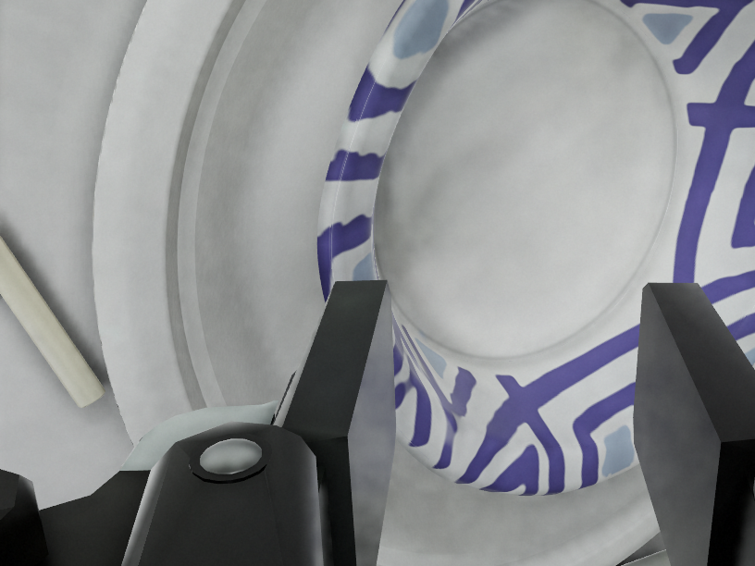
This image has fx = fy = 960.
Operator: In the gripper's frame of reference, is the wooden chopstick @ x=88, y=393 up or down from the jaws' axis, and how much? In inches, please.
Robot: The gripper should go 1.7 in down.
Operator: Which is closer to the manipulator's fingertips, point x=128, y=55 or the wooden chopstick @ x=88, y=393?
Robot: It's point x=128, y=55 that's closer.
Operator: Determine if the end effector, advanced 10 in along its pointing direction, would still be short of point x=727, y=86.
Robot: no
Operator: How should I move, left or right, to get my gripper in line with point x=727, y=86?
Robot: Right, no doubt.
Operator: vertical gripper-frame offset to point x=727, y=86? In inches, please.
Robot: Move 0.3 in up.
